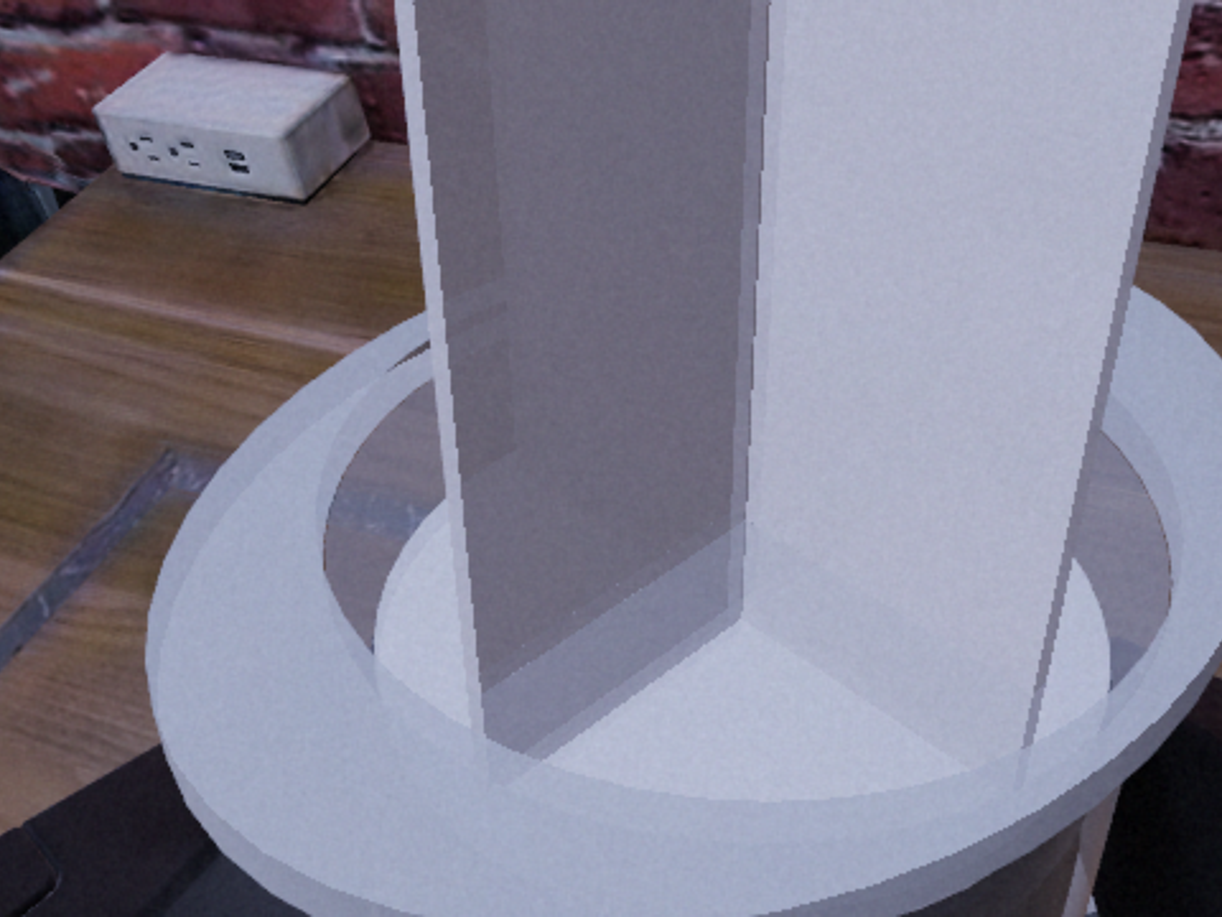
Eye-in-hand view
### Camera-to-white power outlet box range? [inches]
33.1

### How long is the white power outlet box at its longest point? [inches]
6.2

